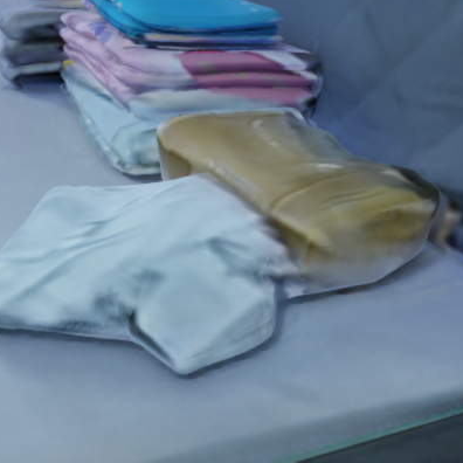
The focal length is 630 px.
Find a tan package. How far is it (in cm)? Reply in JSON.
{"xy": [361, 227], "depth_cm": 62.9}
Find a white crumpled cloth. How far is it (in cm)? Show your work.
Pixel: (221, 275)
Opposite edges: (17, 231), (293, 296)
Size in the image = sqrt((293 - 17)^2 + (296 - 231)^2) = 284 px
Physical size: about 26.9 cm
Depth = focal length * physical size / size in the image = 630 * 26.9 / 284 = 59.7 cm
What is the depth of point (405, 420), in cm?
51.8
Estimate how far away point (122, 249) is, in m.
0.554
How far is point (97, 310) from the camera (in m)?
0.531
